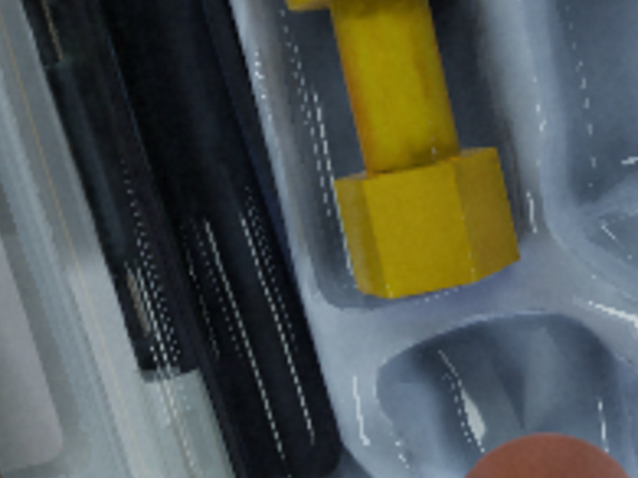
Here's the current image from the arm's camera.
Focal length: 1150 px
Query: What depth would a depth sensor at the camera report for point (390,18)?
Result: Roughly 179 mm from the viewpoint.
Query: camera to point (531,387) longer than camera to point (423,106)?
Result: yes
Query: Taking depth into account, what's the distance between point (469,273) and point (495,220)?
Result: They're about 11 mm apart.
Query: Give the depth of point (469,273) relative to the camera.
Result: Roughly 179 mm.
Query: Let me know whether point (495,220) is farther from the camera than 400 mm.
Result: no
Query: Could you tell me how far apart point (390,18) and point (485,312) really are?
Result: Approximately 53 mm.
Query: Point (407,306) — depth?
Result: Roughly 200 mm from the viewpoint.
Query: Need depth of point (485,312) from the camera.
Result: The depth is 195 mm.
